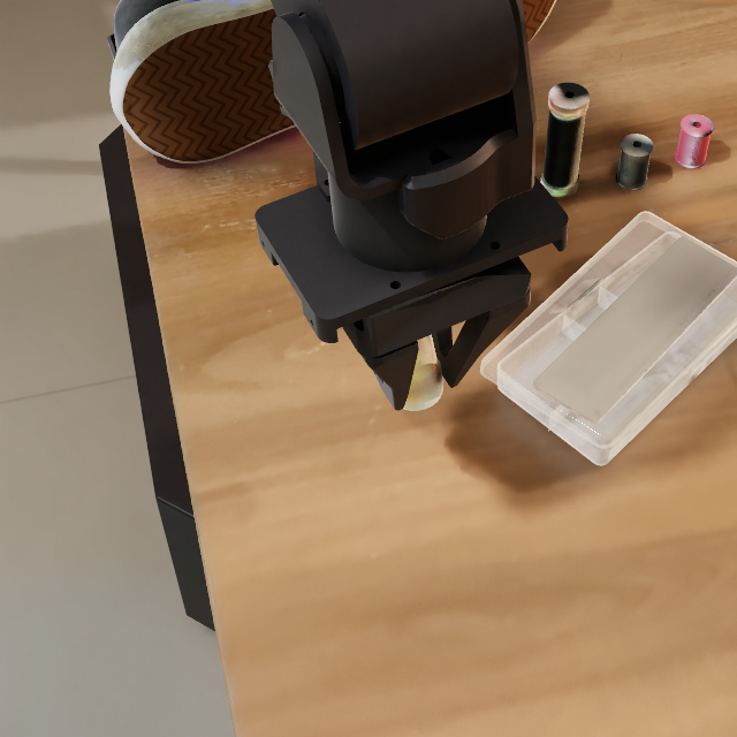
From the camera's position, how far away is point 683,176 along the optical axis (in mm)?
767

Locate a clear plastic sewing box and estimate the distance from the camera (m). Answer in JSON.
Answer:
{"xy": [653, 276], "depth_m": 0.688}

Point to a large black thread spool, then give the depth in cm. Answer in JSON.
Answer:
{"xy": [553, 176], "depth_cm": 75.0}

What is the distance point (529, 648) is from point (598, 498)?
0.271 ft

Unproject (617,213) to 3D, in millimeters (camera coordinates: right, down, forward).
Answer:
(131, -81, 751)

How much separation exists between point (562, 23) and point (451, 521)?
361mm

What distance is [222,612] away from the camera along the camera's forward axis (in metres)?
0.607

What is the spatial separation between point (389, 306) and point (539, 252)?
24.3 centimetres

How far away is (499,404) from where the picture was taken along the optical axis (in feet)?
2.208

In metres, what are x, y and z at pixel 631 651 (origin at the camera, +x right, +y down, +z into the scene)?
(0.109, 0.117, 0.589)

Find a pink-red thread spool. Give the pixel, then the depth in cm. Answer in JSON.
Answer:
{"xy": [693, 146], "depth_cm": 75.9}

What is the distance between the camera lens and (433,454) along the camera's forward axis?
656 millimetres

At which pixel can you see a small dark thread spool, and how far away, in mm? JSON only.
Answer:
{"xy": [630, 161], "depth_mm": 746}

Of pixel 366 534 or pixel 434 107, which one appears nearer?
pixel 434 107

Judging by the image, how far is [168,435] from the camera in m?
1.311

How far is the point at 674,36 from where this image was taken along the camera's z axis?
84.3 cm

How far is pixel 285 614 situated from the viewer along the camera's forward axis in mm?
606

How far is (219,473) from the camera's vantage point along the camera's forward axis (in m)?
0.653

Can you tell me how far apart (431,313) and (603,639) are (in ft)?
0.549

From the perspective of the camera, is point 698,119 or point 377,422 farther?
point 698,119

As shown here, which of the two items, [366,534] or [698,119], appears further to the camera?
[698,119]
